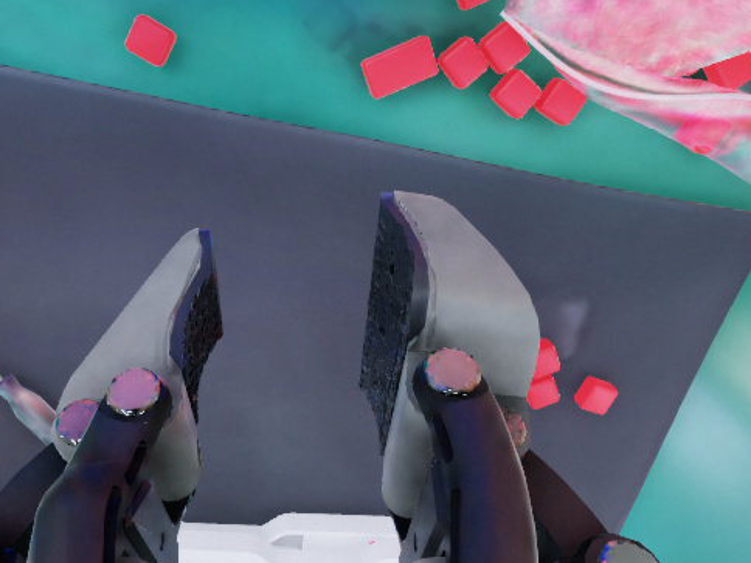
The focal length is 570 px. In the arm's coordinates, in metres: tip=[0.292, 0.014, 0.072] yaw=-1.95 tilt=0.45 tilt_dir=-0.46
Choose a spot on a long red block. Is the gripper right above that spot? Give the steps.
Long red block: pixel (387, 67)
Going straight down, the gripper lands at: (290, 177)
Offset right in the image ≈ 0.029 m
Offset up in the image ≈ 0.034 m
Image right, in the arm's axes = (cos(yaw), sin(yaw)) = (cos(-1.95), sin(-1.95)) = (-0.370, -0.929)
Image up, in the arm's axes = (-sin(yaw), cos(yaw)) = (0.929, -0.370)
Move = offset right × image right + offset up × image up = 0.029 × (-0.370, -0.929) + 0.034 × (0.929, -0.370) = (0.021, -0.040) m
Target = tip + move = (0.292, 0.014) + (0.021, -0.040) = (0.313, -0.026) m
Distance to move = √(0.021² + (-0.040)²) = 0.045 m
Lined up (within 0.02 m)? 0.045 ≥ 0.02, so no
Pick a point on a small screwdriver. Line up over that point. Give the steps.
Small screwdriver: pixel (38, 407)
Going straight down, the gripper lands at: (290, 177)
Offset right in the image ≈ -0.096 m
Offset up in the image ≈ -0.083 m
Image right, in the arm's axes = (cos(yaw), sin(yaw)) = (cos(-1.95), sin(-1.95)) = (-0.370, -0.929)
Image up, in the arm's axes = (-sin(yaw), cos(yaw)) = (0.929, -0.370)
Move = offset right × image right + offset up × image up = -0.096 × (-0.370, -0.929) + (-0.083) × (0.929, -0.370) = (-0.042, 0.120) m
Target = tip + move = (0.292, 0.014) + (-0.042, 0.120) = (0.250, 0.134) m
Distance to move = √((-0.042)² + 0.120²) = 0.127 m
Lined up before the move (within 0.02 m)? 0.127 ≥ 0.02, so no
